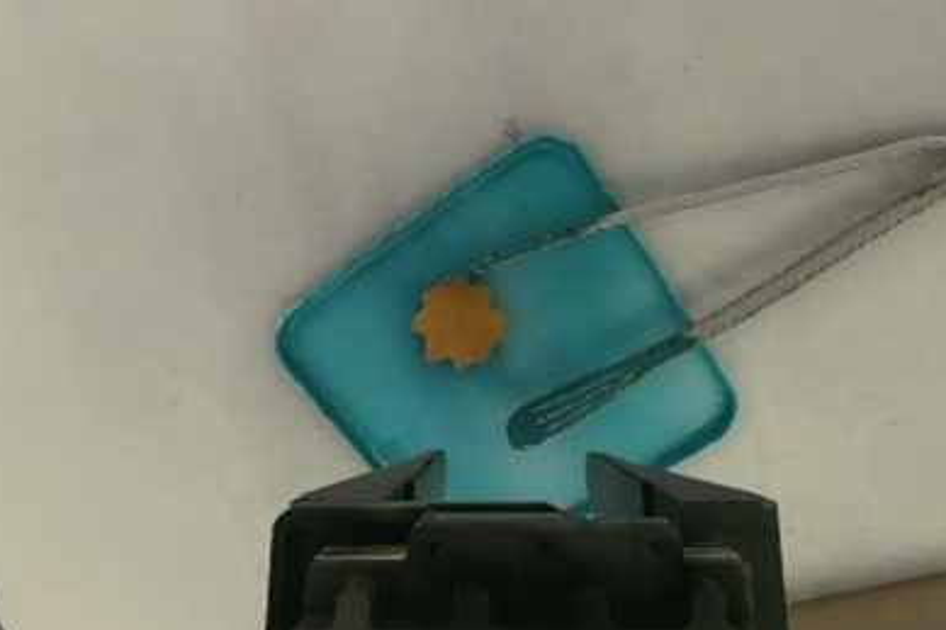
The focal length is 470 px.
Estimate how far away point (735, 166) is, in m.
0.232
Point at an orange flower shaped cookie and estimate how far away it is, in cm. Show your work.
Location: (448, 329)
Opposite edges: (426, 338), (490, 308)
Size in the image = sqrt((490 - 426)^2 + (338 - 308)^2) = 71 px
Physical size ≈ 3.5 cm
Distance from the camera = focal length * physical size / size in the image = 470 * 3.5 / 71 = 23.2 cm
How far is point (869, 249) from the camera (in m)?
0.241
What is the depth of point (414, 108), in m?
0.228
